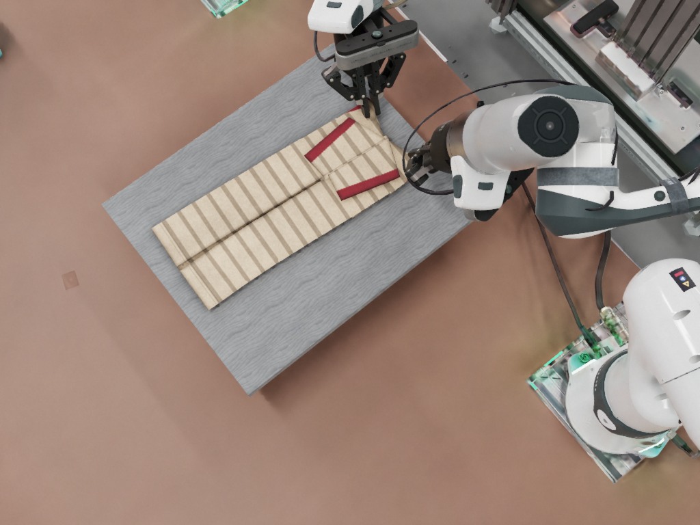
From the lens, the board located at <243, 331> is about 1.2 m away.
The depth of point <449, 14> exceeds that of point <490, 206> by 1.3 m.
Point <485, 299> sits 1.3 m from the camera.
